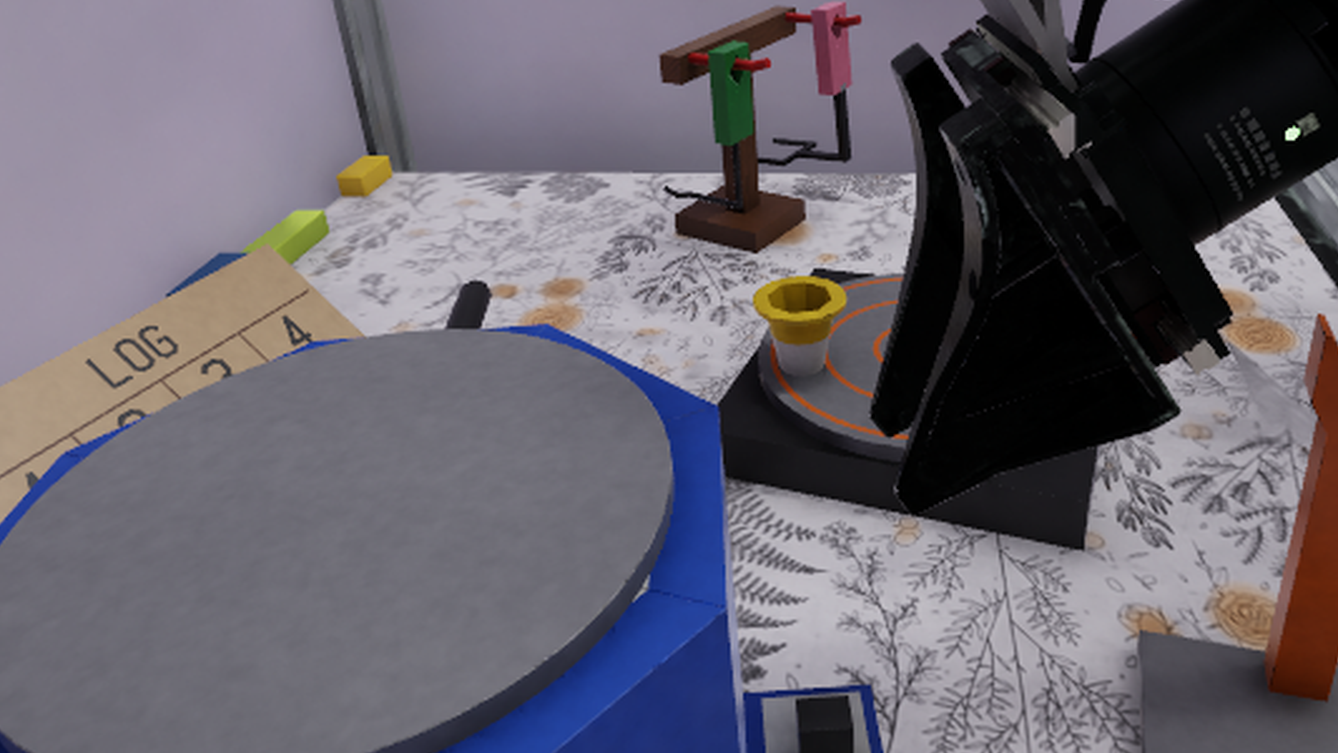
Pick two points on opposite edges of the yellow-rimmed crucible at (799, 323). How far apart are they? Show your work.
Physical size ≈ 4.9 cm
Opposite edges: (799, 276), (799, 375)
Apparent size = 375 − 276 = 99 px
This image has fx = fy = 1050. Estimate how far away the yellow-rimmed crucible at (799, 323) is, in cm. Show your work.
Distance = focal length × physical size / apparent size = 1050 × 4.9 / 99 = 52.0 cm
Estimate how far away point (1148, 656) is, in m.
0.379
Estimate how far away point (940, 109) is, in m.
0.301
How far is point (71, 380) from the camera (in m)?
0.472
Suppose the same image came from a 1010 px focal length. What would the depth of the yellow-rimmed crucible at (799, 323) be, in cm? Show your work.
Distance = focal length × physical size / apparent size = 1010 × 4.9 / 99 = 50.0 cm
